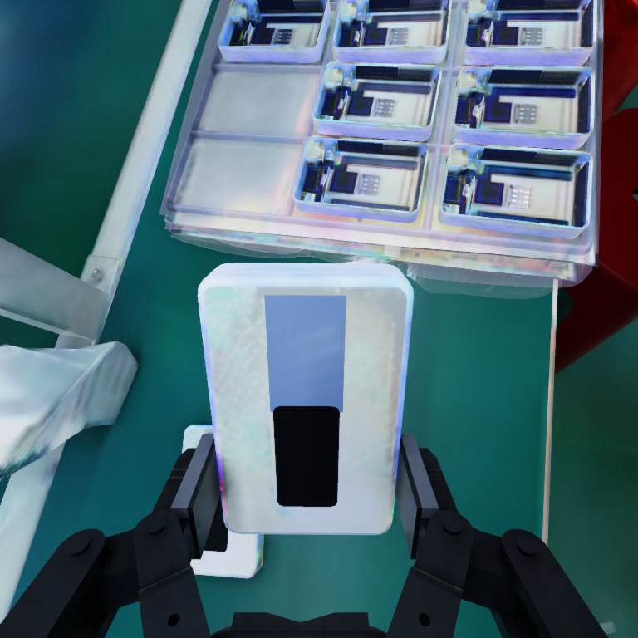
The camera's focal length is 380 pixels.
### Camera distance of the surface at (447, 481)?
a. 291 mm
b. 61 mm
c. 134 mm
a

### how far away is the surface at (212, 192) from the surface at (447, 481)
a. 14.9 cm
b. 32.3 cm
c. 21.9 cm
b

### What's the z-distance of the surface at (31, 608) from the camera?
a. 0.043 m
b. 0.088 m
b

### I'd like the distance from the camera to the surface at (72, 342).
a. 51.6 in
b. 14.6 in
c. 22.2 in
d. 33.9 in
b

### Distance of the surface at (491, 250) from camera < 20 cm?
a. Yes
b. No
b

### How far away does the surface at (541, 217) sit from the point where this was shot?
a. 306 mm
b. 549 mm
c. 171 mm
a

